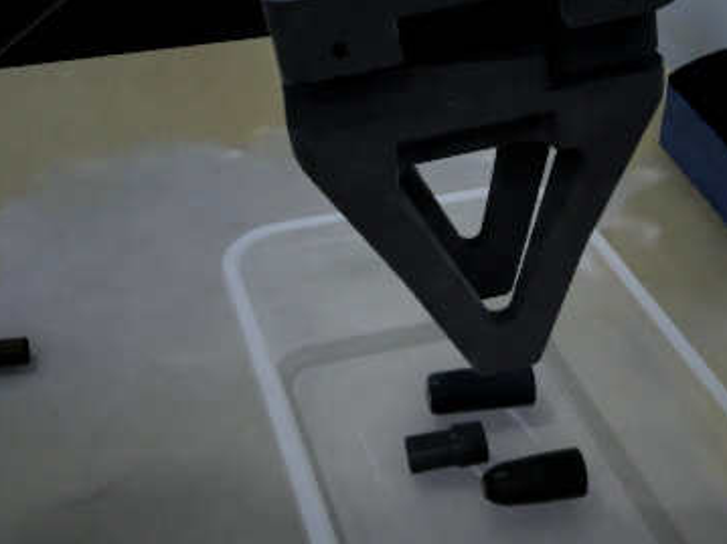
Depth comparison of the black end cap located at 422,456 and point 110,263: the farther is point 110,263.
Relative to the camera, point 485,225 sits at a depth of 27.2 cm.
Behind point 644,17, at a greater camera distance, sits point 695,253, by 24.2 cm.
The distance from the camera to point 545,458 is 32.7 cm.
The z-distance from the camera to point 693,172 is 47.3 cm.
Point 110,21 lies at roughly 73.2 cm from the camera.
